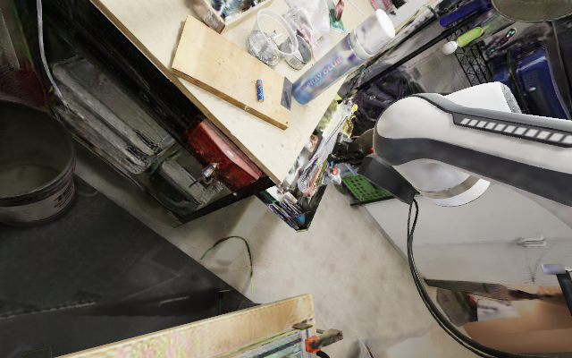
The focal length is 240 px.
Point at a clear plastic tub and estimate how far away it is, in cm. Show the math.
Position in the image: (258, 44)
Edges: (253, 26), (295, 53)
Size in pixels = √((295 - 253)² + (53 - 26)²) = 50 px
Actual size ≈ 11.1 cm
Distance = focal length × actual size / size in pixels = 240 × 11.1 / 50 = 53.3 cm
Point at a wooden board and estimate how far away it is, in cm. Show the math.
Position in the image: (218, 61)
Edges: (178, 43), (291, 101)
Size in pixels = √((291 - 178)² + (101 - 43)²) = 127 px
Actual size ≈ 26.2 cm
Distance = focal length × actual size / size in pixels = 240 × 26.2 / 127 = 49.5 cm
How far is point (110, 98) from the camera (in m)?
0.697
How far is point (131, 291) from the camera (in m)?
1.034
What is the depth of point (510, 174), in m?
0.195
